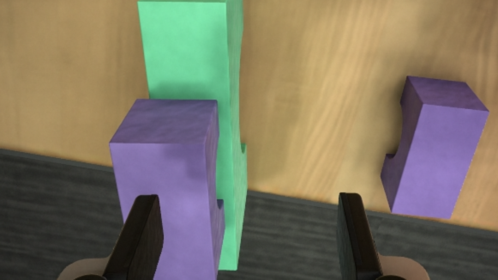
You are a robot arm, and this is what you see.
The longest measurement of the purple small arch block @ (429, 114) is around 8.3 cm.
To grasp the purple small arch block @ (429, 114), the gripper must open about 4.0 cm.
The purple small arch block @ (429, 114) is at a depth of 25.4 cm.
